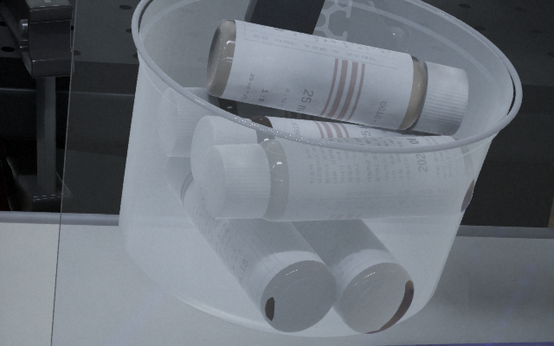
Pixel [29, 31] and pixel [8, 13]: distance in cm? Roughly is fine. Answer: Around 7 centimeters.
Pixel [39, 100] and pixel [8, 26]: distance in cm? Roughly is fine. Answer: Around 4 centimeters.
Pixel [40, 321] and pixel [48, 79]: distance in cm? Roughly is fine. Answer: Around 16 centimeters.
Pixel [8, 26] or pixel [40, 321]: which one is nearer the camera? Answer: Pixel [40, 321] is the nearer one.
